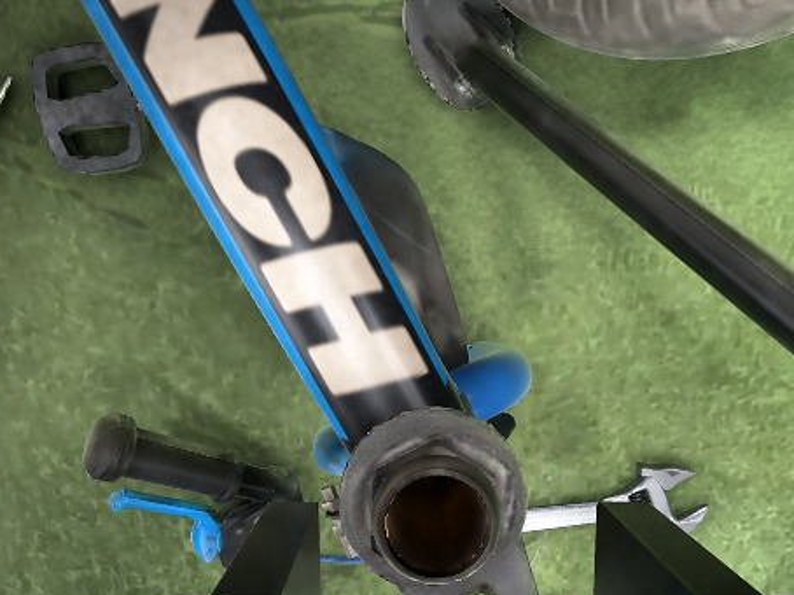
alignment offset from the tool axis to the black stand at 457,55: Right by 2.7 cm, up by 20.8 cm
hand move to the pedal: Left by 21.7 cm, up by 16.1 cm, forward by 33.3 cm
fingertip closer (the black handlebar at 116,448 or the point at 389,557): The point at 389,557
Wrist-cam up/down from the tool axis toward the point at 448,20: Up
TCP advance needed to reach the black stand: 36.2 cm
